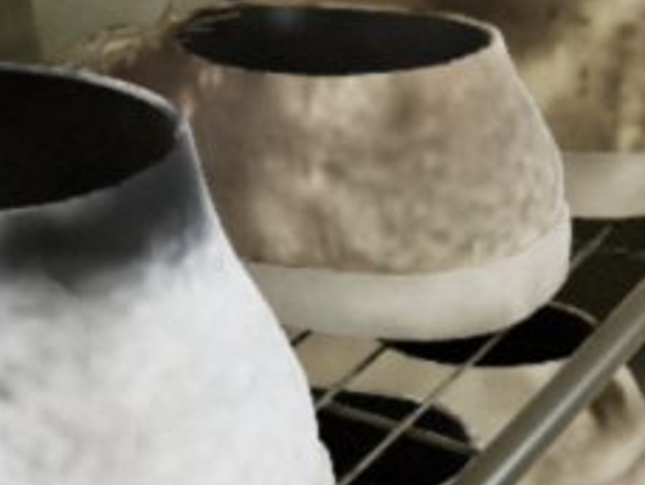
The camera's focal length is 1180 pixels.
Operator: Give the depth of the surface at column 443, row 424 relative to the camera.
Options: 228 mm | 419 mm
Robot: 419 mm
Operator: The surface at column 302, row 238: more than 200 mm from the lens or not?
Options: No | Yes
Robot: Yes
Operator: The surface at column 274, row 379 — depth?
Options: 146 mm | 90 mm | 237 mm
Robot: 237 mm
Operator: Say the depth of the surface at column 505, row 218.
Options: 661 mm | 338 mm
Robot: 338 mm
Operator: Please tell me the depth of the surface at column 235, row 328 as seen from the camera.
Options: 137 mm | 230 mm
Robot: 230 mm
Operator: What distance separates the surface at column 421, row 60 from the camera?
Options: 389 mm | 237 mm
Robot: 389 mm
